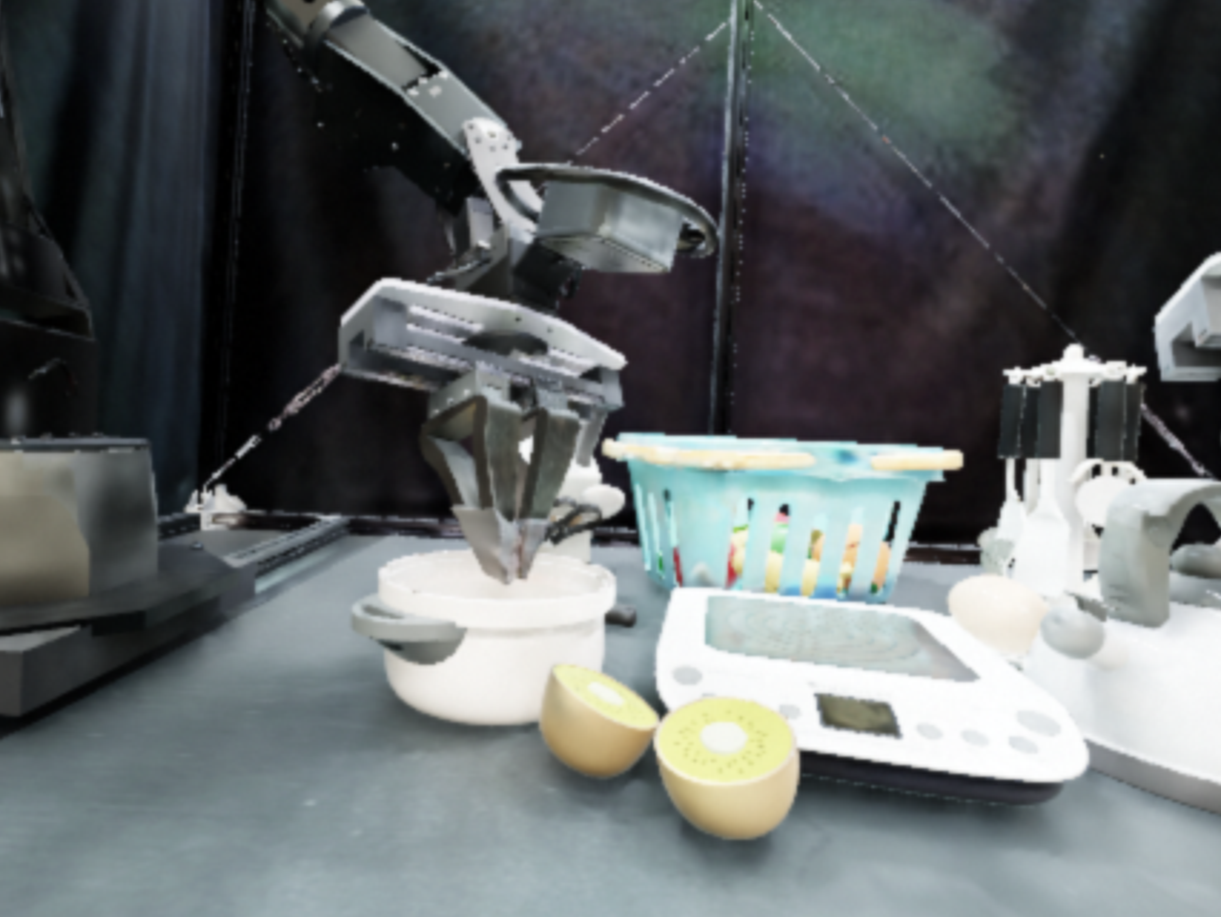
Query: Tell me which of the halved kiwi @ (577, 712) and the white utensil is more distant from the lens.
(a) the halved kiwi
(b) the white utensil
Result: b
Query: Tell me the distance from the viewpoint to the teal basket @ (700, 491).
(a) 13.2 cm
(b) 47.5 cm
(c) 25.0 cm
(d) 90.0 cm
Result: b
Query: I'm curious how wide the halved kiwi @ (577, 712) is.
(a) 9.7 cm
(b) 2.6 cm
(c) 4.1 cm
(d) 6.3 cm
Result: c
